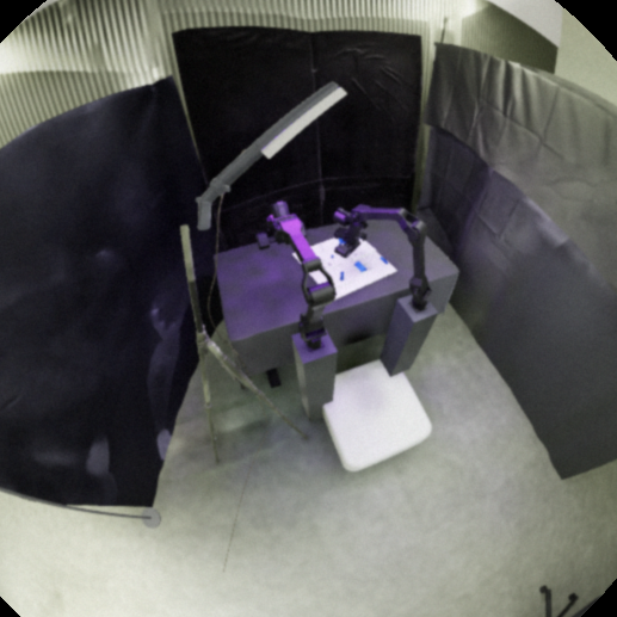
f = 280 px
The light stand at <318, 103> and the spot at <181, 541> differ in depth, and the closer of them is the light stand at <318, 103>.
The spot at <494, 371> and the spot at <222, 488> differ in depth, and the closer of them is the spot at <222, 488>.
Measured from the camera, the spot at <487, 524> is 107 cm away.
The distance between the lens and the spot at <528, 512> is 104 cm.
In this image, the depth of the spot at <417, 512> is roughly 120 cm.
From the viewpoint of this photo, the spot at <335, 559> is 106 cm away.
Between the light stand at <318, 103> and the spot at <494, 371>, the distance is 200 cm.
